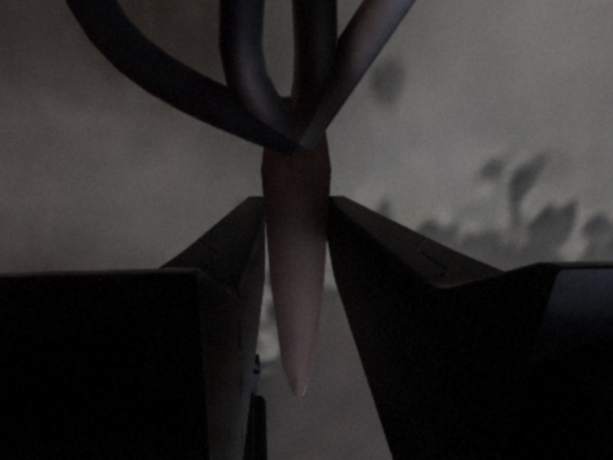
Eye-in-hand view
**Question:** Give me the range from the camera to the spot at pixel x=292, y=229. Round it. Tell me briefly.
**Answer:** Estimated at 11 centimeters.

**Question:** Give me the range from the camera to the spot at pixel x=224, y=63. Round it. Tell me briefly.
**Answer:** Estimated at 9 centimeters.

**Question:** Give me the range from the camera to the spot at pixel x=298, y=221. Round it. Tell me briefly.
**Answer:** Estimated at 11 centimeters.

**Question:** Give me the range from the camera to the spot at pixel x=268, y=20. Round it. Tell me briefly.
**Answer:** Estimated at 14 centimeters.

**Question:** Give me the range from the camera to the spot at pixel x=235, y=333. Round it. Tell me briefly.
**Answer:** Estimated at 6 centimeters.

